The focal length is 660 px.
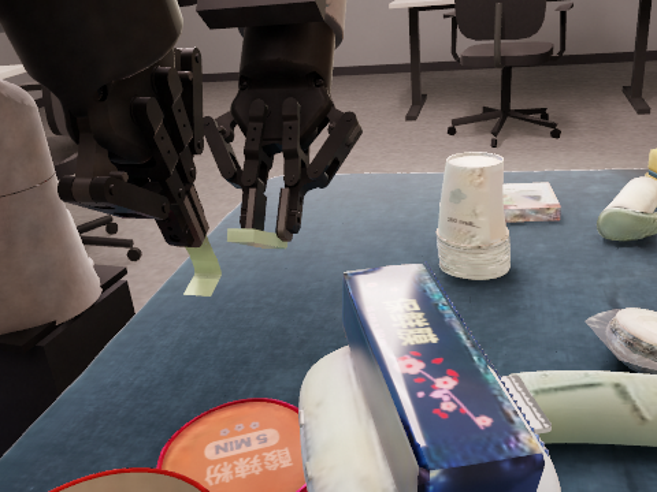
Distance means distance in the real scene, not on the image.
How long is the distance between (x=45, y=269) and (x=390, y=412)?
497 millimetres

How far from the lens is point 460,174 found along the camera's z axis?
642 mm

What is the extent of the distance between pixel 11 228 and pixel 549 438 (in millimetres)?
513

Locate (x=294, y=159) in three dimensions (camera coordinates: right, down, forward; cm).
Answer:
(-2.5, -6.6, 50.1)

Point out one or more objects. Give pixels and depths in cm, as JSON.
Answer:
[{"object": "light green handled utensil", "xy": [622, 212], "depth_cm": 71.1}, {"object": "dark blue box", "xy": [442, 446], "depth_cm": 24.5}]

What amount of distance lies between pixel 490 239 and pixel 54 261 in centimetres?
44.1

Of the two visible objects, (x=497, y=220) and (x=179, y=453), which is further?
(x=497, y=220)

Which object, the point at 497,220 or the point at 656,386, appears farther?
the point at 497,220

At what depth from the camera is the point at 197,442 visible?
0.476 metres

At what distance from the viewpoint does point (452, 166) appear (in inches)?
25.50

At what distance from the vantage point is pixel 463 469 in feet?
0.775

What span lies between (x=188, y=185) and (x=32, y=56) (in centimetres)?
11.7

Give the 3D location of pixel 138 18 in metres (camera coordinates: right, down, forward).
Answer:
(-0.078, -0.094, 0.272)

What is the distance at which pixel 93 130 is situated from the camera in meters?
0.290

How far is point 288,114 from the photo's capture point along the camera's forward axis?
503mm

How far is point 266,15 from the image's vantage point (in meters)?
0.475

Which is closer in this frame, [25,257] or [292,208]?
[292,208]

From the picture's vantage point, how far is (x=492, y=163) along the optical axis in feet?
2.153
